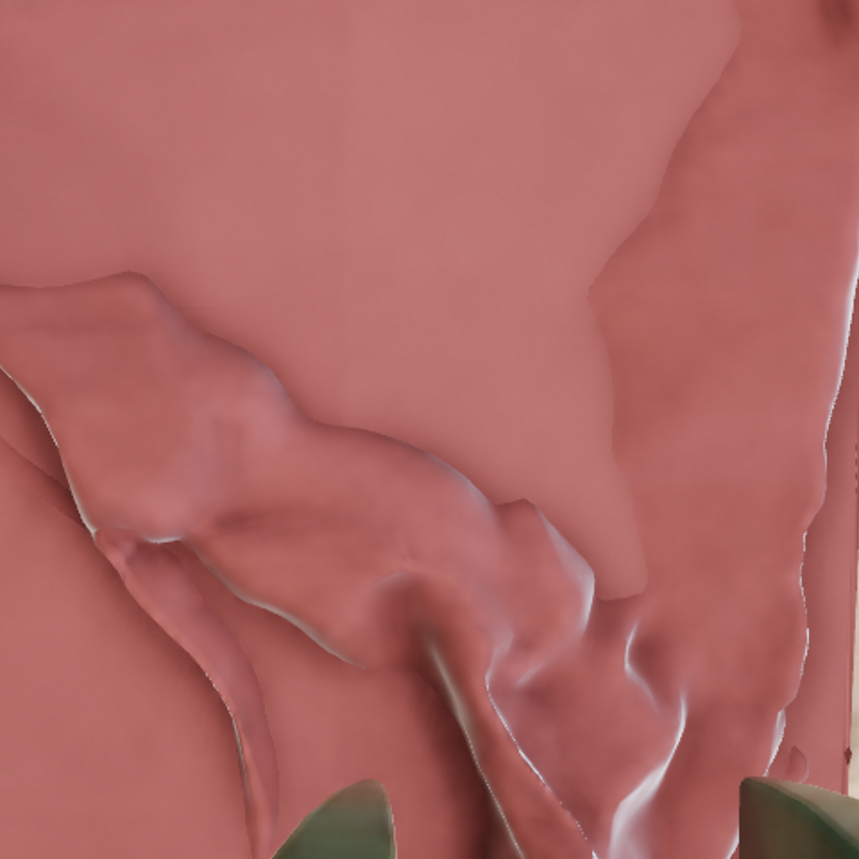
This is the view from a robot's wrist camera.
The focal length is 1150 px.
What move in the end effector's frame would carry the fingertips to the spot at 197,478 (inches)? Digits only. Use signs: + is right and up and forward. [-2.3, 1.4, 4.1]
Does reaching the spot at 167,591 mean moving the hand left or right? left
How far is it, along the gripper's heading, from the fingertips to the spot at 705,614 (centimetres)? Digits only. 12.1
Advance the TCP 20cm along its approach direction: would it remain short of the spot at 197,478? no
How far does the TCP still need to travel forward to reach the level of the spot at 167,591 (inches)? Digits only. 4.4
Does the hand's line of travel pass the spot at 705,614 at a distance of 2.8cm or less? no
